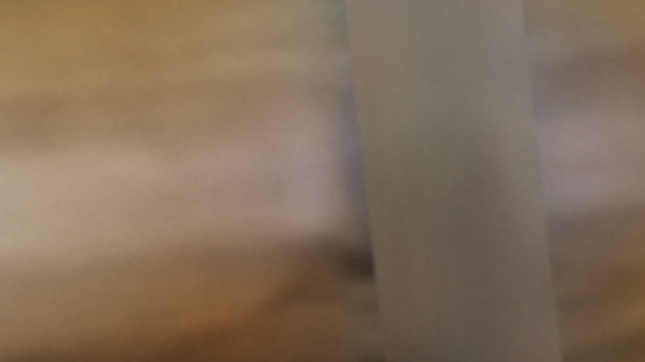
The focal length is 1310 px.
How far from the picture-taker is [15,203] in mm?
132

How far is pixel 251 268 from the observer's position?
13.4 centimetres

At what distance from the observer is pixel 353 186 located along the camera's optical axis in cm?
13.6

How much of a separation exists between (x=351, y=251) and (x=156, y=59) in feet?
0.09

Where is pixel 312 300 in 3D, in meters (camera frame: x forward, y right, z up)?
(0.135, -0.001, -0.012)

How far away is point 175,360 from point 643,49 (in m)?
0.06

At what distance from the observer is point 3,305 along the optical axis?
13.1 cm

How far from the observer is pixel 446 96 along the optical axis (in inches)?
5.40

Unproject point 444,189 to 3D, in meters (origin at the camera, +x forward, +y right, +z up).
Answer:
(0.137, 0.012, -0.001)

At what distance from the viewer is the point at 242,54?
13.5 centimetres

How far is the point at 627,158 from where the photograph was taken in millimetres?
139

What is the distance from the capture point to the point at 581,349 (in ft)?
0.45

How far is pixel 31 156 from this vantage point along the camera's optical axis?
132 mm

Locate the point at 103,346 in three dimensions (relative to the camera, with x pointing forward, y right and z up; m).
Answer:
(0.132, -0.022, -0.017)
